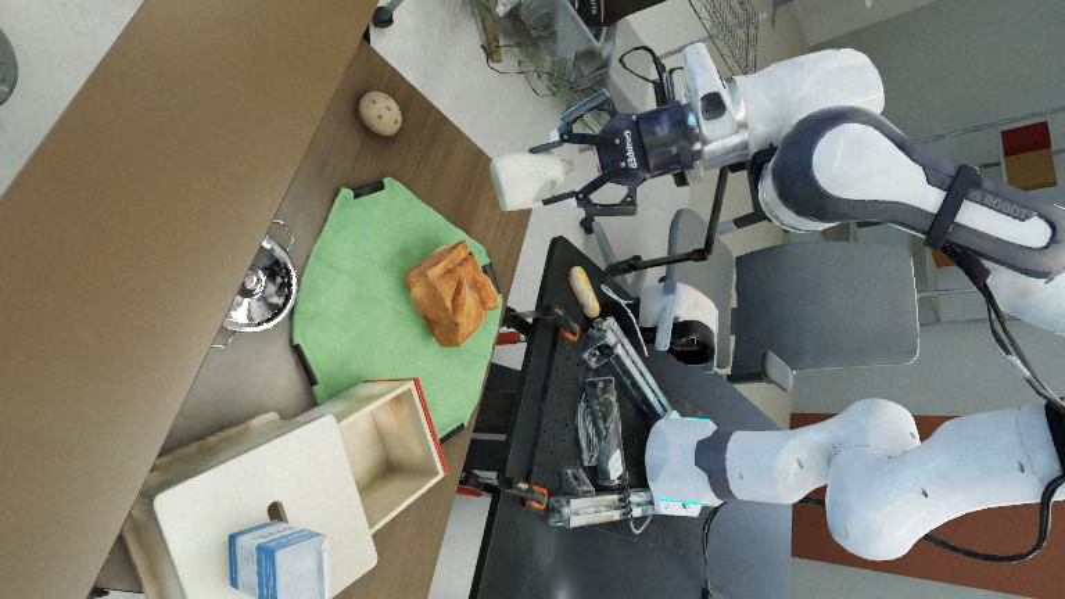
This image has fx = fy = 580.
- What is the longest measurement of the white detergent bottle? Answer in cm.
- Taking its longest dimension, the white detergent bottle measures about 8.9 centimeters.
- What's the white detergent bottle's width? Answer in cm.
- The true width of the white detergent bottle is 5.8 centimeters.
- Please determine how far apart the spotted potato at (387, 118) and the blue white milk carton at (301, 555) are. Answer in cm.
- distance from the spotted potato at (387, 118) to the blue white milk carton at (301, 555) is roughly 49.9 centimeters
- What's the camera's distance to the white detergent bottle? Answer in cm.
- The camera sees the white detergent bottle at a depth of 64.1 centimeters.
